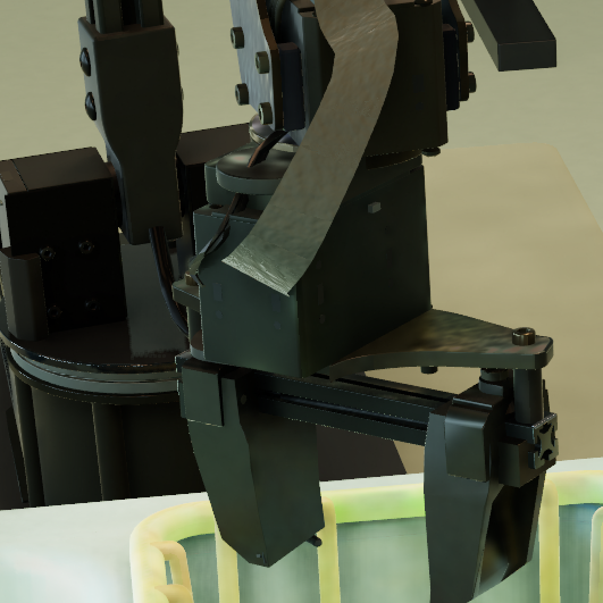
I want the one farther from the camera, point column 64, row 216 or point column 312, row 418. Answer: Point column 64, row 216.
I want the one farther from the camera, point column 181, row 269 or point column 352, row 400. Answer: Point column 181, row 269.
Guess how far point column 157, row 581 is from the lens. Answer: 812 millimetres.
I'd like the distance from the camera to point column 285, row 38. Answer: 737 millimetres.
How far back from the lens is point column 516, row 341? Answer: 749 millimetres.
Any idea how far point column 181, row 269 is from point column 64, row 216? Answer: 57 millimetres.
